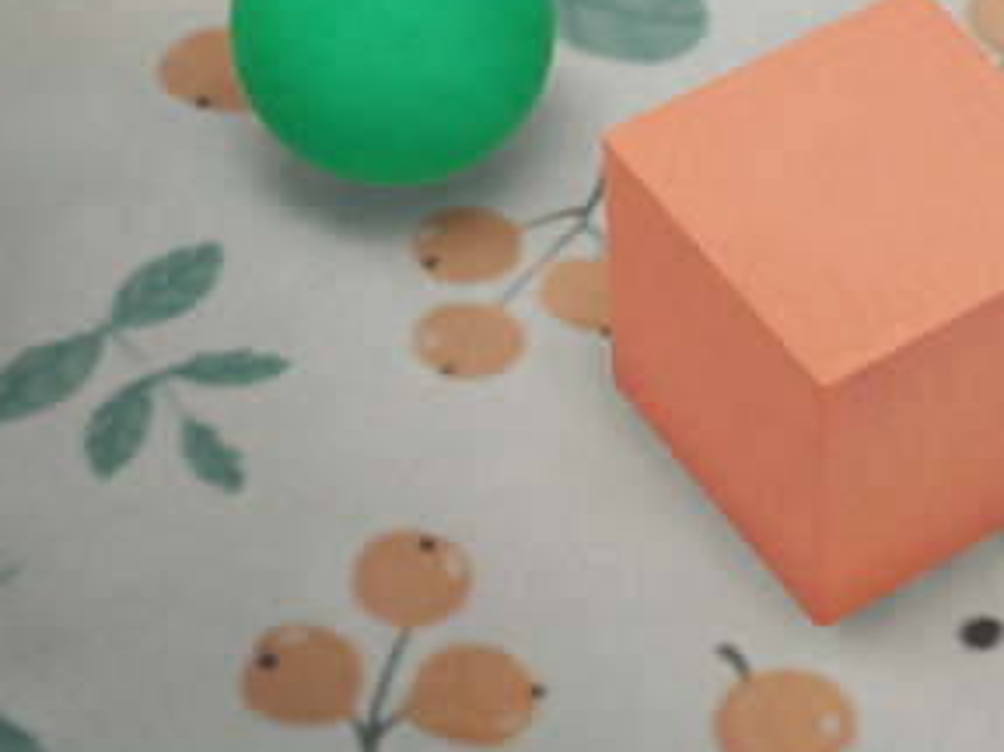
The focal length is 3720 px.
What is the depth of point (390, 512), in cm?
67.7
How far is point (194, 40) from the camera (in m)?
0.761
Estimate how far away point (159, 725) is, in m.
0.643
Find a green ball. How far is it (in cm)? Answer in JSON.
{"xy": [456, 29], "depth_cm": 69.5}
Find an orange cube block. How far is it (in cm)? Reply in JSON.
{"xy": [774, 243], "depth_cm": 63.6}
